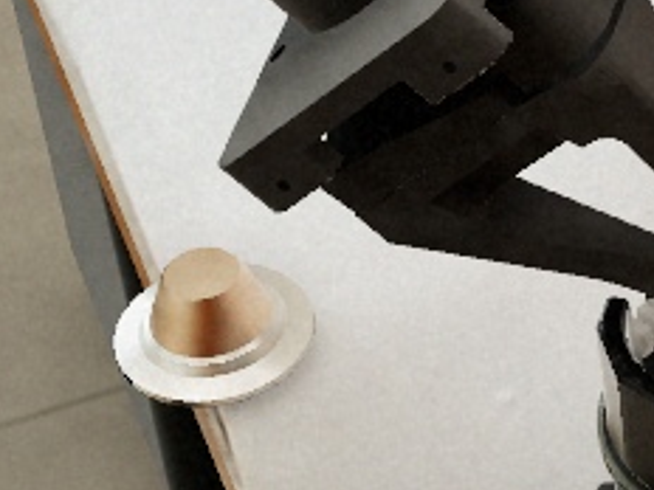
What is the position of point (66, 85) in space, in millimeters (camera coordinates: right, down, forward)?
(-65, -40, 953)

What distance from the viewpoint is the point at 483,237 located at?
0.672m

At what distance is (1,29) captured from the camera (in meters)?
2.157

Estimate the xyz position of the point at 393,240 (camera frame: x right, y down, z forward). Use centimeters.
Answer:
(1.2, -0.1, 67.3)

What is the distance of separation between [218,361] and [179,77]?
0.111 meters

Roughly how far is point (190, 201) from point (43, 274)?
1.102 metres

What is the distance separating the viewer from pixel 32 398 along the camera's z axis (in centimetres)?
192.8

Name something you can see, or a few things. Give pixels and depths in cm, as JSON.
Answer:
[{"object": "copper-gold truncated cone", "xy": [210, 336], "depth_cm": 84.7}]

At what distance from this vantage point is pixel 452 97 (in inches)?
25.79

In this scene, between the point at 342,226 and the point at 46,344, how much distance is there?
1081 millimetres

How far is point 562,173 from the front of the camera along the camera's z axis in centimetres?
89.1

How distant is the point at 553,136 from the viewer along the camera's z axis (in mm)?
656

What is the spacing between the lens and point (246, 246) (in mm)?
886

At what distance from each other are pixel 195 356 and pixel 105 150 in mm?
88

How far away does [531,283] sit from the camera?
0.864m
